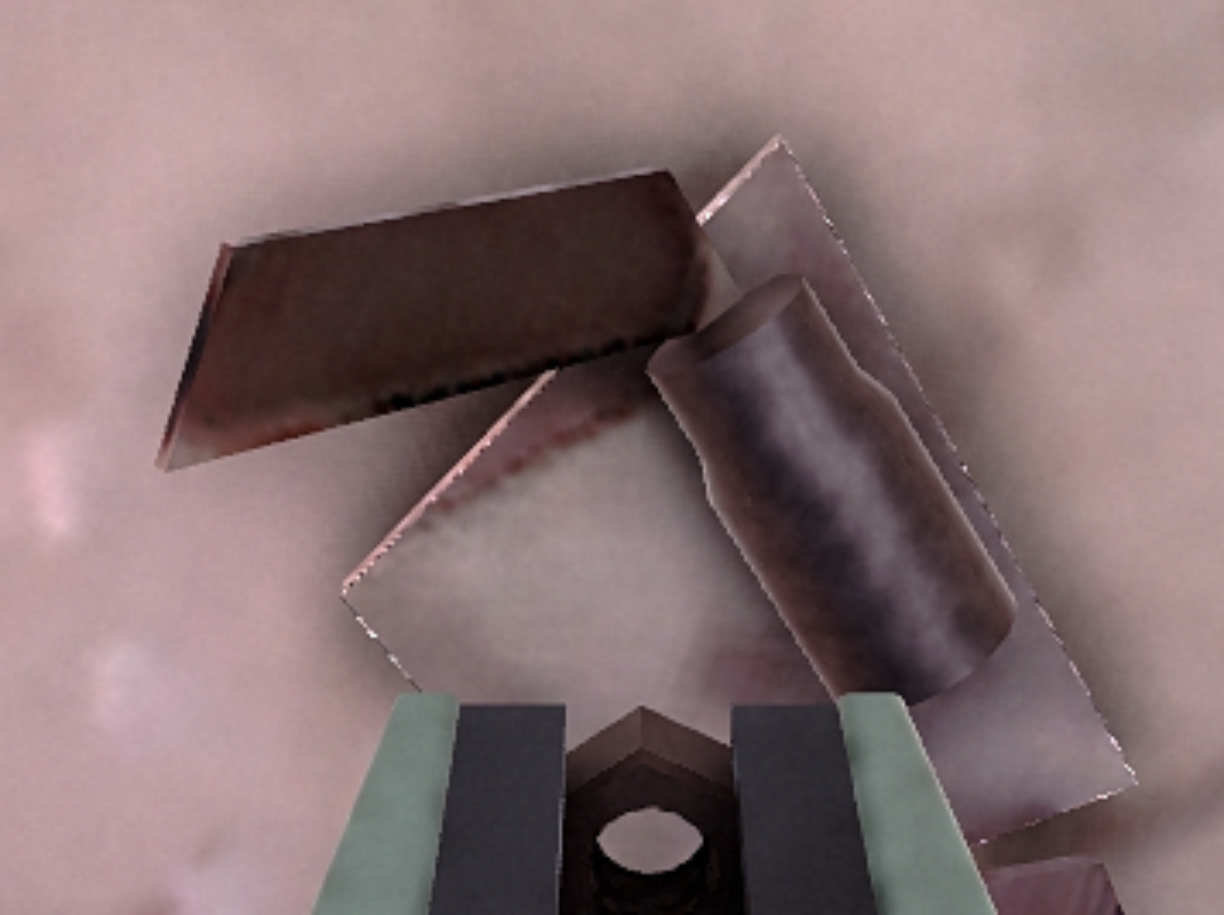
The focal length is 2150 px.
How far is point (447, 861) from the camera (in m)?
0.133
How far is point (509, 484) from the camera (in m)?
0.209
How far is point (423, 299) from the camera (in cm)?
18.6
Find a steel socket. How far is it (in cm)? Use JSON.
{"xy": [790, 478], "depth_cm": 19.3}
